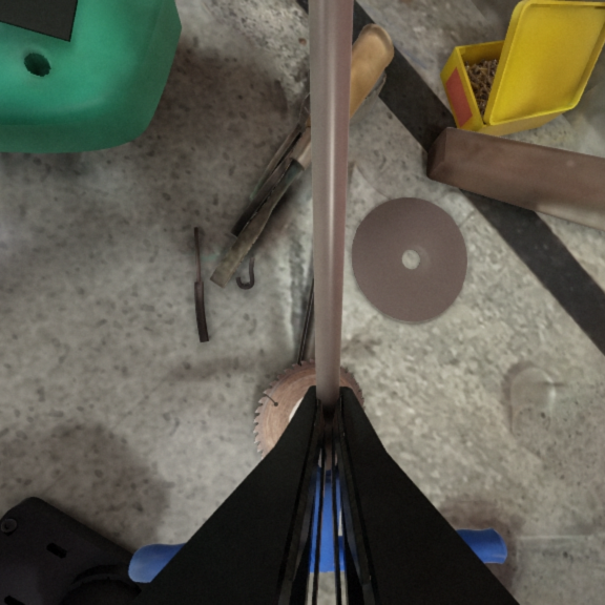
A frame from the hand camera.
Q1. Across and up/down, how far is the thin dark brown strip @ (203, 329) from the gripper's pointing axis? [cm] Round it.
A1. 11 left / 6 down

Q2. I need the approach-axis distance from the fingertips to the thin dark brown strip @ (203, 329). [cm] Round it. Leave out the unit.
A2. 13

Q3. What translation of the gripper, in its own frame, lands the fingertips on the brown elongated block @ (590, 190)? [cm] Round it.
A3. 25 right / 4 up / 23 forward

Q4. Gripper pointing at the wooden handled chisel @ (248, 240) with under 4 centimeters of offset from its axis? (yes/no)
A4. no

